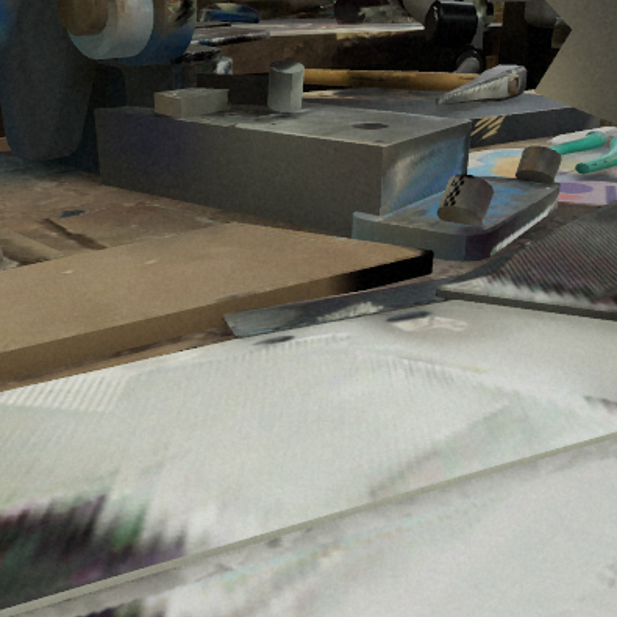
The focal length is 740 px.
Q1. What's the camera's distance to the white sheet seen at <514, 383>? No need to be exact. Say it as you would aloud.
A1. Twenty-one centimetres

Q2. For this image, determine the depth of the dark steel strip seen at <353, 310>. No need to be exact. Say it as you would aloud.
A2. Twenty-five centimetres

Q3. Which one is more in the foreground, the spot at pixel <135, 531> or the brown flat board seen at <67, 316>?
A3. The spot at pixel <135, 531>

Q4. What's the camera depth reading for the spot at pixel <439, 85>? No need to be exact. Say it as you would aloud.
A4. Sixty-four centimetres

